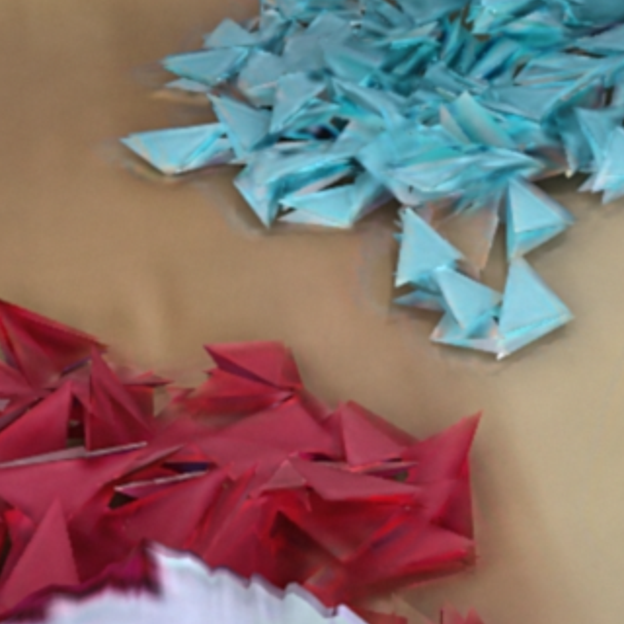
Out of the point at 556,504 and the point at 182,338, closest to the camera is the point at 556,504.
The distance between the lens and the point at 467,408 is 28.3 cm.
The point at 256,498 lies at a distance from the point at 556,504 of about 5.3 cm.
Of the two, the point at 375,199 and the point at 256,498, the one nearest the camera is the point at 256,498.
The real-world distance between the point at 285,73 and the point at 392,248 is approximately 6.5 cm.
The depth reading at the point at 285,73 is 36.5 cm.
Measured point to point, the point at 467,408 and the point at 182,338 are 6.3 cm apart.
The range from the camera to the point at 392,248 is 32.7 cm.
